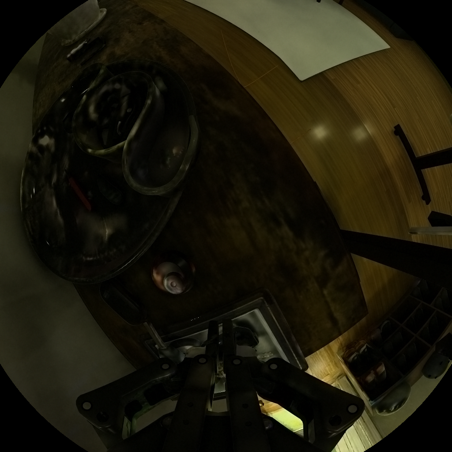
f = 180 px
- in-plane offset from the tool axis to the round stepped knob at <179, 270>: left: 1.6 inches; up: 1.2 inches
- left-right and up-down from the gripper axis to the point at <154, 97>: left: 2.5 inches; up: 7.7 inches
- alignment offset from the gripper's centerline to the point at <54, 299>: left: 9.0 inches; down: 1.0 inches
- alignment offset from the gripper's centerline to the point at <229, 192>: right: 0.3 inches; up: 4.0 inches
- the point at <54, 299> distance along gripper axis: 1.1 inches
